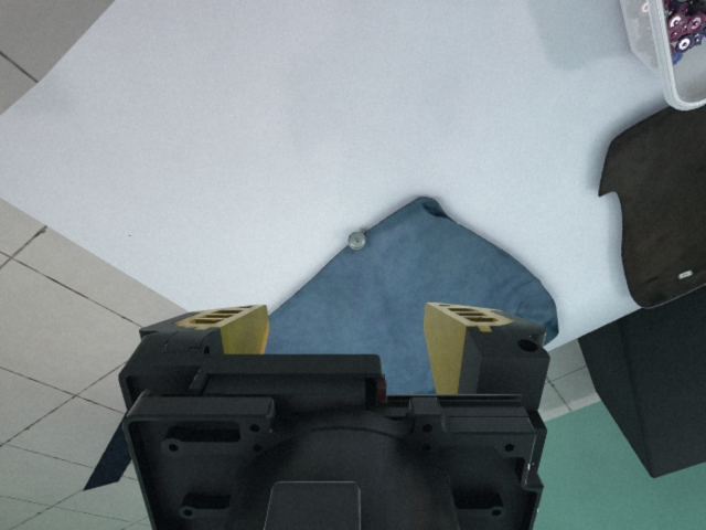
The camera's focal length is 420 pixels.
- Which object lies further away from the lens, the spot at pixel (698, 114) or the spot at pixel (415, 17)?
- The spot at pixel (698, 114)
- What distance separates the spot at pixel (514, 129) from the camera?
- 38.5 centimeters
- Let me know the depth of the spot at pixel (570, 286).
- 55.0 centimeters
- Estimate depth: the spot at pixel (125, 212).
- 38.5 centimeters
